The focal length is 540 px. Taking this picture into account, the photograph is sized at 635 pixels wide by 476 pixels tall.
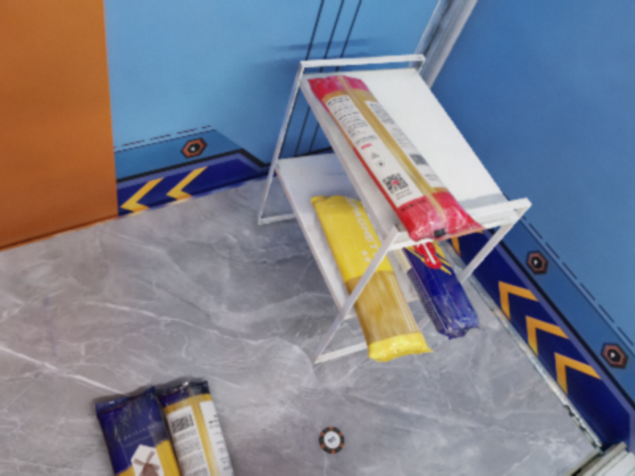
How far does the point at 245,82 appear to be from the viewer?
2.825ft

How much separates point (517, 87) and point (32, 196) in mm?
794

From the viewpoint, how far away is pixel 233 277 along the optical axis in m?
0.924

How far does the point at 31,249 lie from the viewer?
864mm

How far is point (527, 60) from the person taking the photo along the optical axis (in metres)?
0.874

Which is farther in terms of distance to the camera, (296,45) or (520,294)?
(520,294)

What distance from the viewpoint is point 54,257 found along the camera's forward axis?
0.865m

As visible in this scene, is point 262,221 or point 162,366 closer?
point 162,366

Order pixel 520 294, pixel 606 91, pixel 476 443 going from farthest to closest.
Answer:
pixel 520 294, pixel 476 443, pixel 606 91

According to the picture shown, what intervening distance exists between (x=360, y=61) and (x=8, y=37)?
1.428ft

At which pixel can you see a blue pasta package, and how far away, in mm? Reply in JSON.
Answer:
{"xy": [443, 300], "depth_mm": 753}

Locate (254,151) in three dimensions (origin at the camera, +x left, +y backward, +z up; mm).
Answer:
(118, -1018, 163)

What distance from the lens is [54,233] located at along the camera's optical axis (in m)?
0.910

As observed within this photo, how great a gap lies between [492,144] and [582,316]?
13.34 inches

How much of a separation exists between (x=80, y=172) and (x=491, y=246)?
0.621 meters

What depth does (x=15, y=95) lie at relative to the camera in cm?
67.0

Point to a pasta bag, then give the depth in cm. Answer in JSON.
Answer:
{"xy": [365, 117], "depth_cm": 67.1}

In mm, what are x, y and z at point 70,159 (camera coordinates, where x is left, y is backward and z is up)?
(365, -799, 116)

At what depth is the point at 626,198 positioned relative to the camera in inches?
31.61
